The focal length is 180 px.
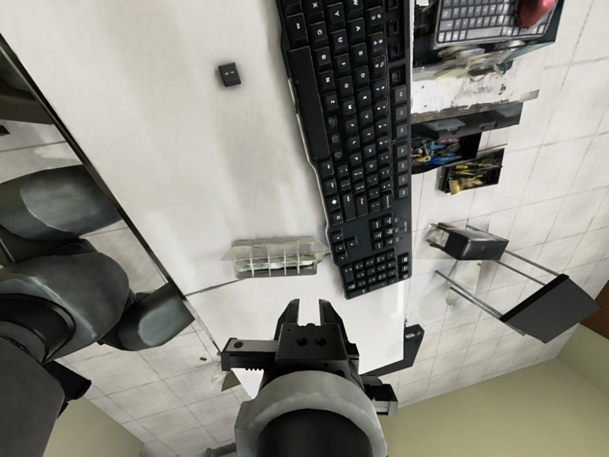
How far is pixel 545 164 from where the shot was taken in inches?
46.20

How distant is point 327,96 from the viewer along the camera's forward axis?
202 mm

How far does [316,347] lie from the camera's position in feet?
0.309

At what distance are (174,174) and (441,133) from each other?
33.32 inches

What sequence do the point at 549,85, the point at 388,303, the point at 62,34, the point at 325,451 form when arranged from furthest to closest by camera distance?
the point at 549,85 → the point at 388,303 → the point at 62,34 → the point at 325,451

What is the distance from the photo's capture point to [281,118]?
220 millimetres

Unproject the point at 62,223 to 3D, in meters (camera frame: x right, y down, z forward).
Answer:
(-0.320, -0.007, 0.241)

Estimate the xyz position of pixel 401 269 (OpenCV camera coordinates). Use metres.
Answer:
(0.173, 0.073, 0.327)

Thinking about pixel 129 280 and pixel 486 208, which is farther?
pixel 486 208

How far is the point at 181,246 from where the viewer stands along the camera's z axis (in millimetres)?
262

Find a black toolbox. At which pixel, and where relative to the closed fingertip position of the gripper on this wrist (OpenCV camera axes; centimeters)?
(473, 147), offset (87.7, -49.7, 76.0)

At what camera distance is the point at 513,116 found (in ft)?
2.269

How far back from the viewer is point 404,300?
1468mm

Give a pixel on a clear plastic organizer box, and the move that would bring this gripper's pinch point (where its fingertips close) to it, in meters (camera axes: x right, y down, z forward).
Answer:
(280, 253), offset (-0.032, -0.047, 0.017)

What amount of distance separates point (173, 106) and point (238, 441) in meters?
0.278

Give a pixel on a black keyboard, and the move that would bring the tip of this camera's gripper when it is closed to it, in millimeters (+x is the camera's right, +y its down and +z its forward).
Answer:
(361, 46), offset (56, -266, -4)

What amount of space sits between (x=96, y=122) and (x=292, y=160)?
212 millimetres

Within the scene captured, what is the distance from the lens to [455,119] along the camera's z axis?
0.660 m

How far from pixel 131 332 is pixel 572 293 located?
5.954 ft

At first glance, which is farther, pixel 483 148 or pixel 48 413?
pixel 483 148

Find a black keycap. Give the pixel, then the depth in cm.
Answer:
[231, 76], 18.9 cm
